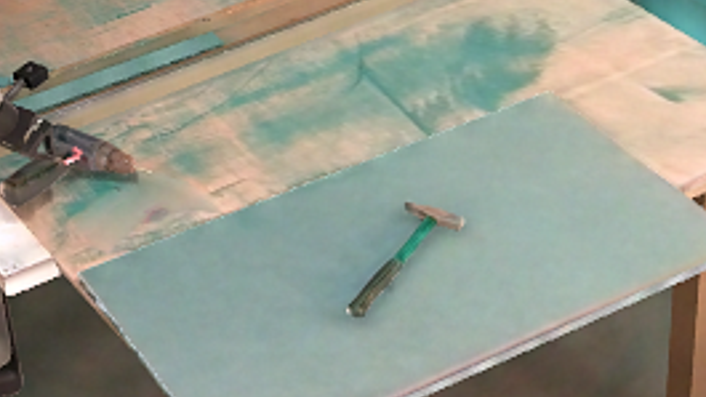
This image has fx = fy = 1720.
Q1. I want to know how far the plain green board at (43,102) is from the camera. Use feet. Tell me briefly.
A1. Looks like 10.0 ft.

Q2. distance camera the surface at (11,203)
Use feet. Tell me briefly.
A2. Close to 9.4 ft.

Q3. how far is it the large plain sheet at (566,209) to the plain green board at (43,102)
Use feet. Tell me briefly.
A3. Estimated: 3.1 ft.

Q4. Measure how far the cordless drill at (33,174) and the surface at (11,203) are from each other. Use feet. Tell me briefly.
A4. They're about 0.2 ft apart.

Q5. Find the depth of the large plain sheet at (566,209). Use feet. Tell me briefly.
A5. 9.0 ft.

Q6. which one is more distant the surface at (105,137) or the surface at (217,361)
Tell me briefly.
A6. It would be the surface at (105,137).

Q7. Estimate the real-world distance between the surface at (81,222) and the surface at (459,174). Use feet. Tell me briefly.
A7. Roughly 2.0 ft in a straight line.

Q8. Which lies at the greater depth: the surface at (467,297) or the surface at (686,78)? Tell me briefly.
A8. It's the surface at (686,78).

